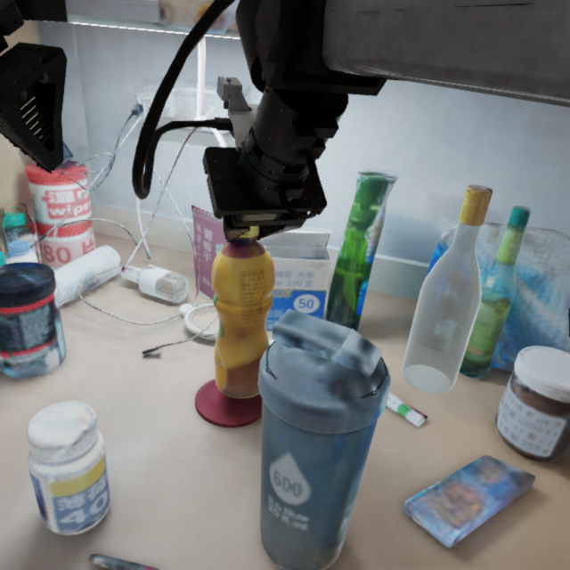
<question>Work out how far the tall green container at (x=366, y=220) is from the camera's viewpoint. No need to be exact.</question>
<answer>The camera is 66 cm from the tall green container at (x=366, y=220).</answer>
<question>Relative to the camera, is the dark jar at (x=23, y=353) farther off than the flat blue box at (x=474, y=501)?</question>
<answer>Yes.</answer>
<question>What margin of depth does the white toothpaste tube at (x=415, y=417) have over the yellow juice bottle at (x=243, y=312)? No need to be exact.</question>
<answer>9 cm.</answer>
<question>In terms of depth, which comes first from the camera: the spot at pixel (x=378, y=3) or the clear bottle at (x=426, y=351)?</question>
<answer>The spot at pixel (x=378, y=3) is nearer the lens.</answer>
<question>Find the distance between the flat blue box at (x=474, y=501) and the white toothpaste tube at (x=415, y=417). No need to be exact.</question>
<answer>Around 13 cm.</answer>
